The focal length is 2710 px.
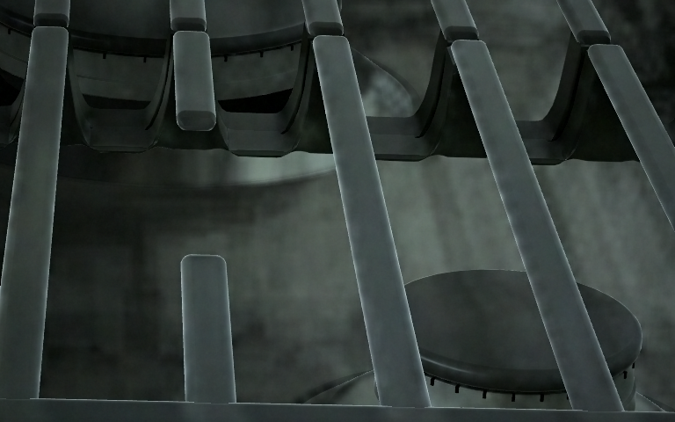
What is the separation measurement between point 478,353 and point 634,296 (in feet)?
0.444

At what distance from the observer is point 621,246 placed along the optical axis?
2.408ft

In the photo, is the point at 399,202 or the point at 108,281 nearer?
the point at 108,281

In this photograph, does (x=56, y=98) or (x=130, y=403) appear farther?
(x=56, y=98)

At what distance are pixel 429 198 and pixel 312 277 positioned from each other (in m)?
0.070

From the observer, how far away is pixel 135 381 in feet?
2.087

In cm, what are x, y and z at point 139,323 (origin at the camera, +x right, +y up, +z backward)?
(-4.9, -2.8, -66.8)

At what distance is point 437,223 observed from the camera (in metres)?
0.743

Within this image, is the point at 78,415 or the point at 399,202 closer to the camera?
the point at 78,415

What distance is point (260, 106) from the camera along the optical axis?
0.795 meters

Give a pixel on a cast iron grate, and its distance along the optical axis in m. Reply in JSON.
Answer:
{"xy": [592, 128], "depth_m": 0.683}

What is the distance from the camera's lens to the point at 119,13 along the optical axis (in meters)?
0.788

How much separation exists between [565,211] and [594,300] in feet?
0.500

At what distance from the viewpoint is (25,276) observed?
52.5 cm

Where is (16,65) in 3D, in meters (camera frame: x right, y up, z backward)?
(-0.094, 0.042, -0.789)

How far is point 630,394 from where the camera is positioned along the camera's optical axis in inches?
23.30

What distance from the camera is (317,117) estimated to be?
677 millimetres

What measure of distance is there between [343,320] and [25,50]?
0.528 feet
